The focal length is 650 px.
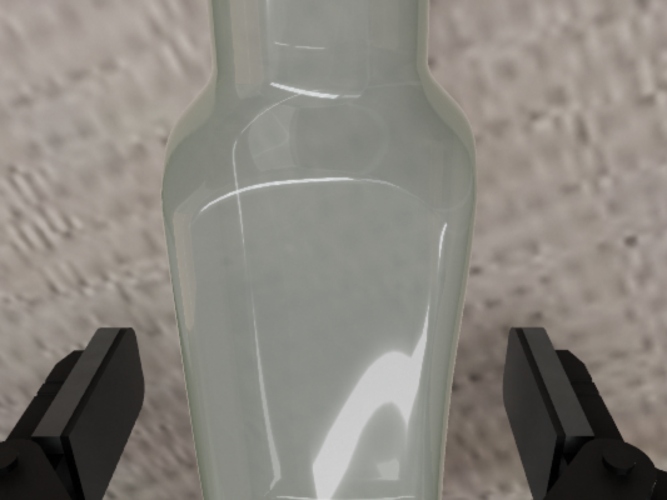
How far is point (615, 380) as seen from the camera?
0.195 metres

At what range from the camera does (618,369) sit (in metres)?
0.193

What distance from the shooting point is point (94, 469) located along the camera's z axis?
5.00 inches

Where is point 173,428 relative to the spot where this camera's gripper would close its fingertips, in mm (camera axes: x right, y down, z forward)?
(-48, 34, 51)

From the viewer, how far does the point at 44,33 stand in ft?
0.503

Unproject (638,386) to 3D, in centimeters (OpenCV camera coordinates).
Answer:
(9.3, 4.2, 19.6)

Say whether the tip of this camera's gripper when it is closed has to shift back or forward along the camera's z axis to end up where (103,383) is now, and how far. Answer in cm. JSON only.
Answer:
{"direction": "back", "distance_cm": 2.6}

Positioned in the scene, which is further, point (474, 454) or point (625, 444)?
point (474, 454)

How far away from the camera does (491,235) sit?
17.4 centimetres

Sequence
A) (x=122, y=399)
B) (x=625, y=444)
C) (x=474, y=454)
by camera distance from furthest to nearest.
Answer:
(x=474, y=454) > (x=122, y=399) > (x=625, y=444)

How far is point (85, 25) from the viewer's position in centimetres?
15.2

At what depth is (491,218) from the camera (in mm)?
171

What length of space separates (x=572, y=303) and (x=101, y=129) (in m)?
0.134

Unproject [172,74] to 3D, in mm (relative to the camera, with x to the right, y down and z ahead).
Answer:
(-38, -42, 157)

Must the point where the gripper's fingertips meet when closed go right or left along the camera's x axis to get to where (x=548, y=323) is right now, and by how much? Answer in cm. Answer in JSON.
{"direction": "right", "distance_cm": 6.4}

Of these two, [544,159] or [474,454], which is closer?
[544,159]

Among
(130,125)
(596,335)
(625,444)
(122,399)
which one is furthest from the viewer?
(596,335)

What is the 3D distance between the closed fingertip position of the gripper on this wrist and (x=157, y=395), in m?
0.072

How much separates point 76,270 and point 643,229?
0.154 metres

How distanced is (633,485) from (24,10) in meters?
0.157

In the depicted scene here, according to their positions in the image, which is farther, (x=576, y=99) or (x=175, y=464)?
(x=175, y=464)

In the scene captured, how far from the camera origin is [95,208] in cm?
17.4

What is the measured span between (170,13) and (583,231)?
11.7 centimetres

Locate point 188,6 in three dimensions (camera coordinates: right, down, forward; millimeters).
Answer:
(-33, -55, 150)

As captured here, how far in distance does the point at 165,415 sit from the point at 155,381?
0.013m

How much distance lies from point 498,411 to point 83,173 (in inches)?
5.47

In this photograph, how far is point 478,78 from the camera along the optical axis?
6.09 inches
